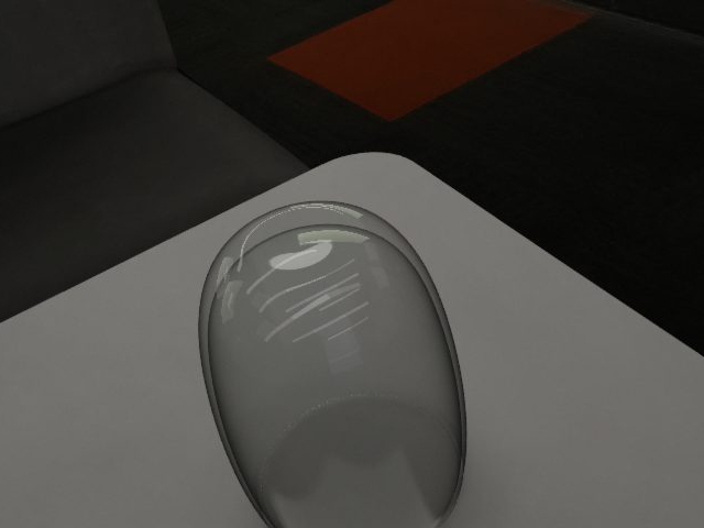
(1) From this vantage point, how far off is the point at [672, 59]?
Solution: 1.79 m
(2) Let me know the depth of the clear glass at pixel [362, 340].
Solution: 0.22 m
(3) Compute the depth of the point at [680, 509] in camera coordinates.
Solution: 0.27 m
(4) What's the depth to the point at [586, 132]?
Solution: 1.62 m
